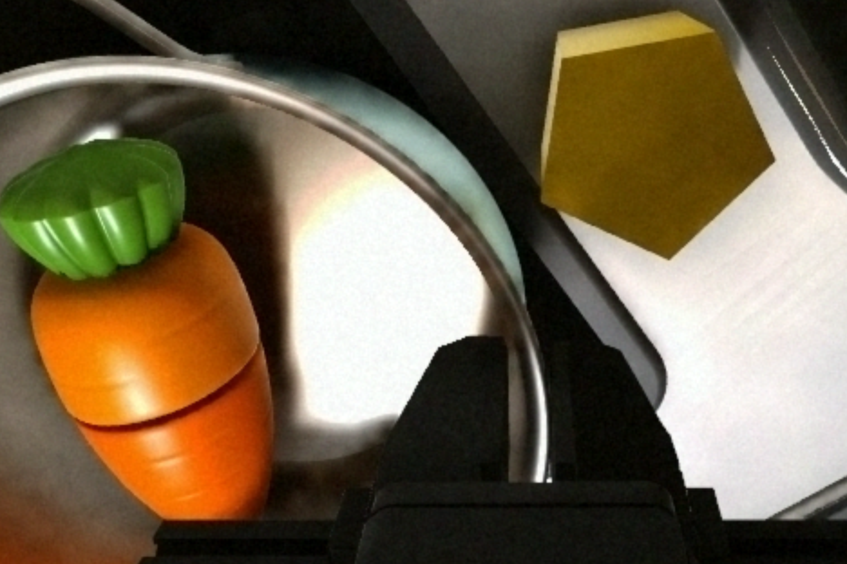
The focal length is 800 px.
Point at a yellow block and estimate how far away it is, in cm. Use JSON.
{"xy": [614, 96], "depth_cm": 13.0}
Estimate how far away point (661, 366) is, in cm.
18.8
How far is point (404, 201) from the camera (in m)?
0.172
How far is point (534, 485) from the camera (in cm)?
7.3
